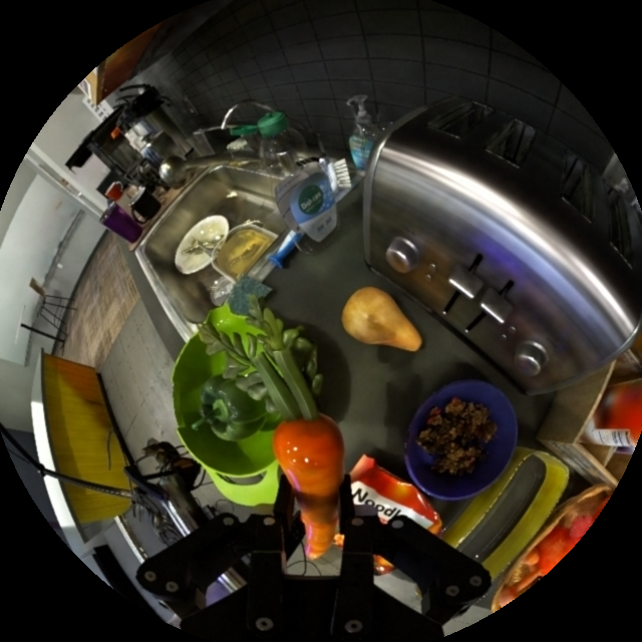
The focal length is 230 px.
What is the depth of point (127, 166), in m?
0.744
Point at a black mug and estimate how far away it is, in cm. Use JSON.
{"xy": [149, 204], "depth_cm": 56.4}
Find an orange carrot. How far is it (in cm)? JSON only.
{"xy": [322, 446], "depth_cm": 10.3}
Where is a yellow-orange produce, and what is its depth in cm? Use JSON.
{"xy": [369, 323], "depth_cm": 25.4}
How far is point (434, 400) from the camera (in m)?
0.247
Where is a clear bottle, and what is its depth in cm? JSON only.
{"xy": [307, 185], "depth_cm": 25.5}
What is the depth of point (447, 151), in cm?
13.0
